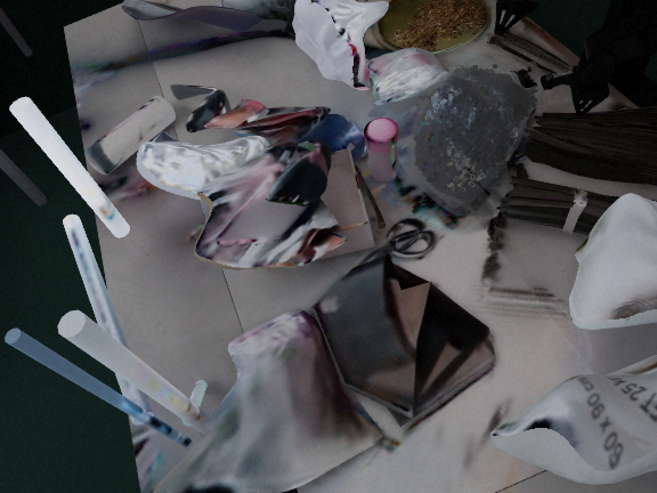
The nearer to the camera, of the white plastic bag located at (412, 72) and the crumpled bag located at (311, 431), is the crumpled bag.
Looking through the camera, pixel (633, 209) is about 101.0 cm away.
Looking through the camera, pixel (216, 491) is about 89.3 cm away.
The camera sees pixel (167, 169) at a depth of 119.8 cm.
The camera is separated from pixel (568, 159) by 124.2 cm.
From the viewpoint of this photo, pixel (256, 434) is 95.5 cm away.
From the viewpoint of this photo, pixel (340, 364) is 106.6 cm away.
